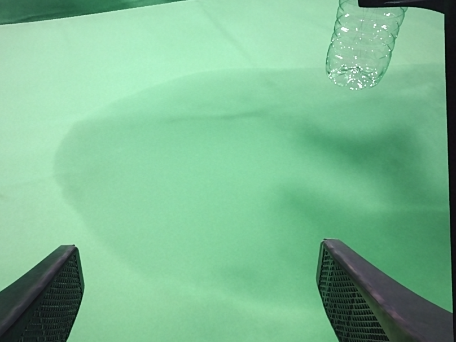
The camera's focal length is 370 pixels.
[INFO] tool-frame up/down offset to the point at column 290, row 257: down 8.4 centimetres
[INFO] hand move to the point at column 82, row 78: left 14.6 centimetres, then up 1.5 centimetres, then forward 36.7 centimetres
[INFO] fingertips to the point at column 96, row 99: 34.5 centimetres
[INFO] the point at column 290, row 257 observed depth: 28.1 centimetres
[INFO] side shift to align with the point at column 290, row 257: right 6.8 centimetres
